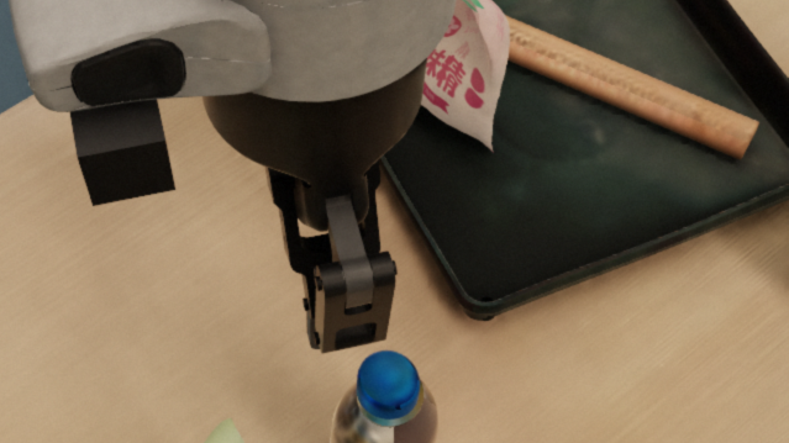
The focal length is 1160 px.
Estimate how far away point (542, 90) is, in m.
0.831
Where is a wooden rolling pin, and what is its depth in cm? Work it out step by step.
Position in the image: (621, 86)
Edge pixels: (616, 107), (632, 69)
Size in the image = √((632 - 616)² + (107 - 69)²) = 41 px
Physical size ≈ 2.8 cm
Distance from the camera = focal length × physical size / size in the image = 1160 × 2.8 / 41 = 79.2 cm
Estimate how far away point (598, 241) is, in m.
0.771
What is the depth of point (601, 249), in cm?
76.8
